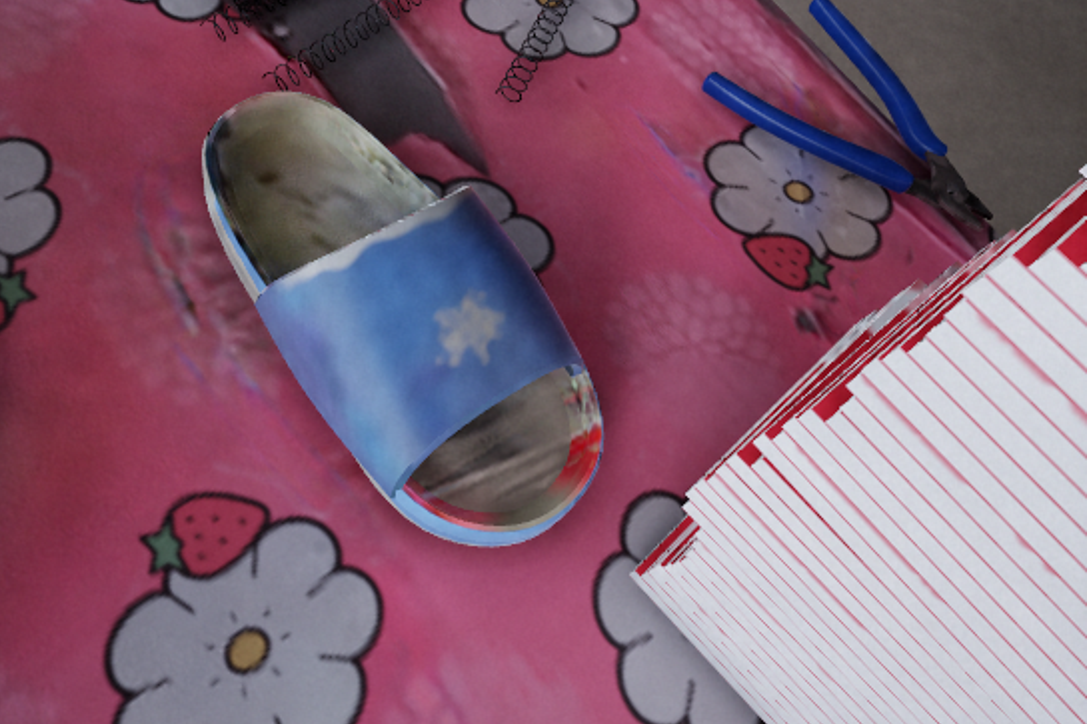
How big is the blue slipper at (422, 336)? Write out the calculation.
Actual span: about 17.9 cm
Opposite edges: (260, 94), (549, 527)
Apparent span = sqrt((549 - 260)^2 + (527 - 94)^2) = 521 px
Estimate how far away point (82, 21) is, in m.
0.348
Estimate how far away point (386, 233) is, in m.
0.258
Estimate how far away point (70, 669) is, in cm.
24.7
